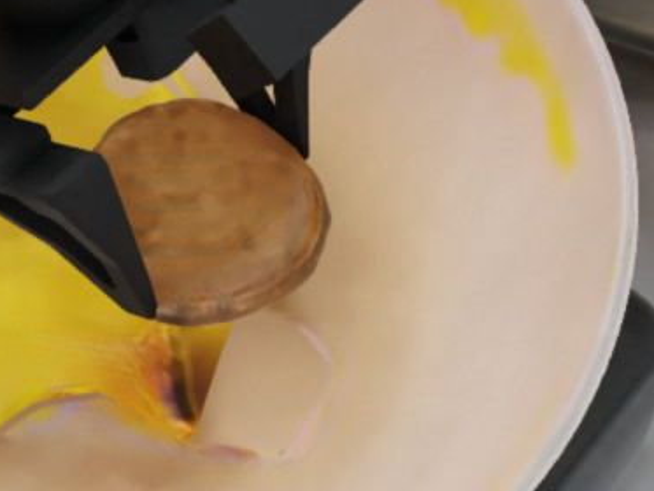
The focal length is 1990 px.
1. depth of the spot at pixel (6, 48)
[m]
I'd estimate 0.562m.
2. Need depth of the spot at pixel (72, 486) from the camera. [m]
Depth: 0.628m.
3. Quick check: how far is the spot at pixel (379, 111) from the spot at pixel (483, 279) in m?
I'd say 0.081m.
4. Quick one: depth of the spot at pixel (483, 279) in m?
It's roughly 0.646m from the lens.
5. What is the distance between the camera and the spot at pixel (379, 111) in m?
Somewhere near 0.693m.
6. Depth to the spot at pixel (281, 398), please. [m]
It's 0.649m away.
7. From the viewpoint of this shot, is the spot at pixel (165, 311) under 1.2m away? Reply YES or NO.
YES
